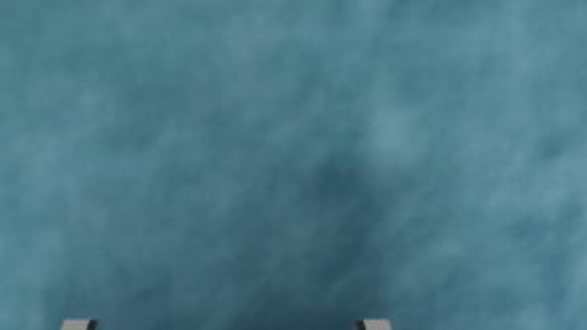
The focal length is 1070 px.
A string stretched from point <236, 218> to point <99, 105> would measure 4.7 centimetres.
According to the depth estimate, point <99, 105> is 26.5 centimetres from the camera.
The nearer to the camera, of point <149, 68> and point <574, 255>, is point <149, 68>.
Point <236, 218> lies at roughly 28.3 centimetres from the camera.
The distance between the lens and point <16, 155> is 26.3 centimetres.
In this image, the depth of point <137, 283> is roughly 28.1 centimetres.
